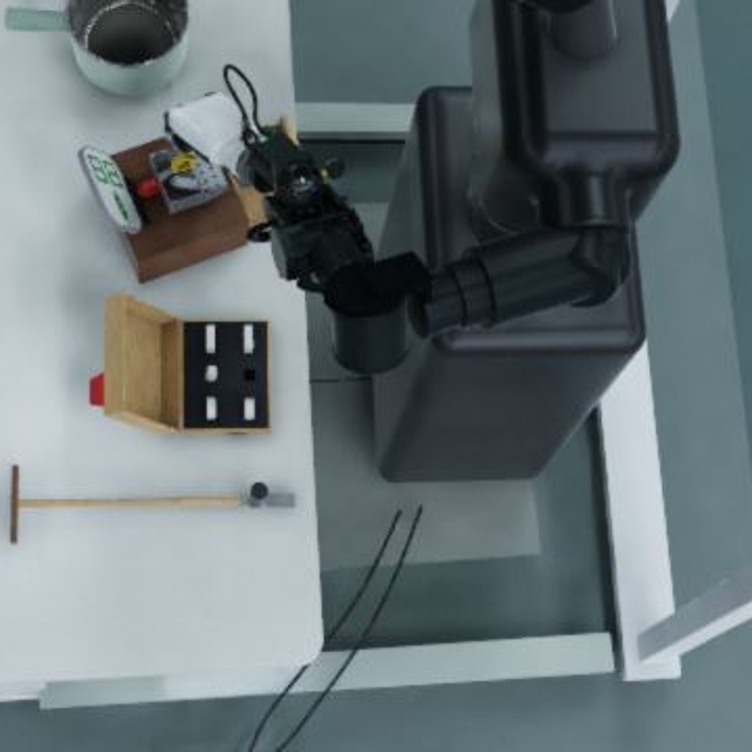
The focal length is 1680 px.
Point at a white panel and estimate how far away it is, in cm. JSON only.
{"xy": [124, 216], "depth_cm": 208.3}
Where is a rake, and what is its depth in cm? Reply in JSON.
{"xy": [287, 500], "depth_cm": 212.5}
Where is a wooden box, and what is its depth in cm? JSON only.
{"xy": [166, 370], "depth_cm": 215.9}
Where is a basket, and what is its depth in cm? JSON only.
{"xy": [214, 178], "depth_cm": 214.2}
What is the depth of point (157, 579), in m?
2.087
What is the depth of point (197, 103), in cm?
201.7
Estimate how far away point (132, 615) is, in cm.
207.0
